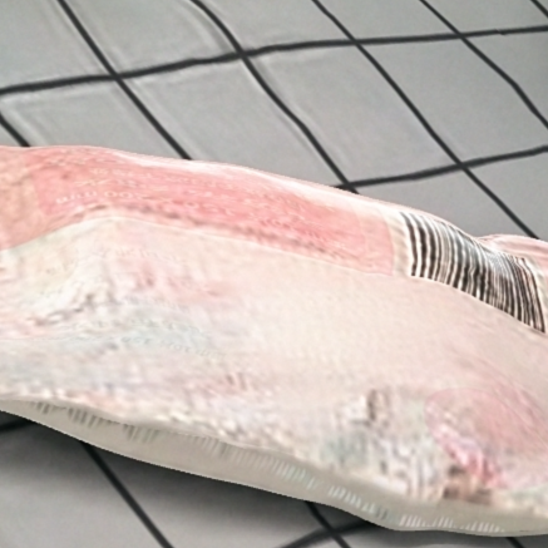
> Where along the depth axis is the spot at pixel <138, 192>, counting from the camera?
~55.1 cm
> depth from camera for the spot at pixel <546, 473>
~54.4 cm
> Say whether the spot at pixel <256, 290> is located less than 100 cm from the camera that shot this. (yes/no)
Yes
> does the spot at pixel <109, 383> exceed 120 cm in distance from the camera
(yes/no)
No
